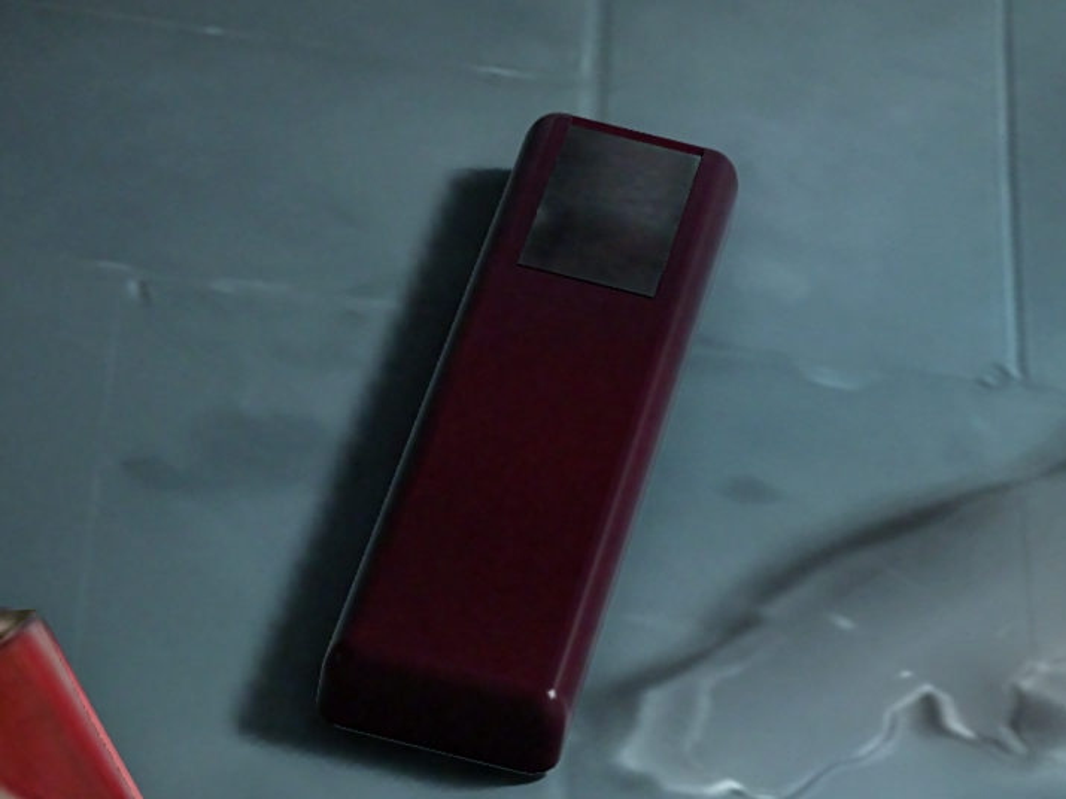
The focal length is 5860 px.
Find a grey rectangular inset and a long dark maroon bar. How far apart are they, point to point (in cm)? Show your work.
Grey rectangular inset: at (588, 222), depth ≈ 121.1 cm
Long dark maroon bar: at (530, 380), depth ≈ 116.4 cm
Gap across the image ≈ 3.4 cm
Depth gap = 121.1 - 116.4 = 4.7 cm
Total distance = √(gap across the image² + depth gap²) = √(3.4² + 4.7²) = 5.8 cm
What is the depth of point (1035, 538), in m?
1.183
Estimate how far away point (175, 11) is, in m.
1.283
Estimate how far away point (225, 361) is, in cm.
118.3
